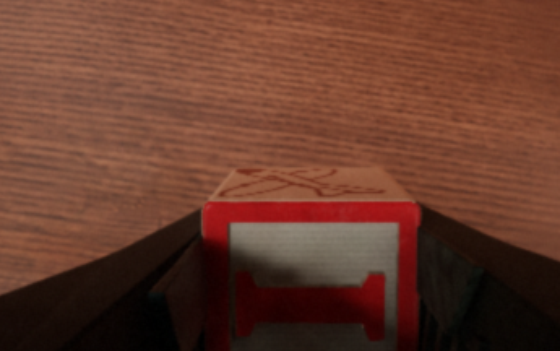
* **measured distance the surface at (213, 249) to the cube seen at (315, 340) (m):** 0.019
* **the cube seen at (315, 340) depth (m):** 0.072
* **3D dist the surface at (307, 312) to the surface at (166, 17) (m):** 0.114
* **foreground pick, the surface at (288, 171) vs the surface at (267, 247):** surface at (267, 247)
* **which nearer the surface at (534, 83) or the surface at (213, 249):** surface at (213, 249)
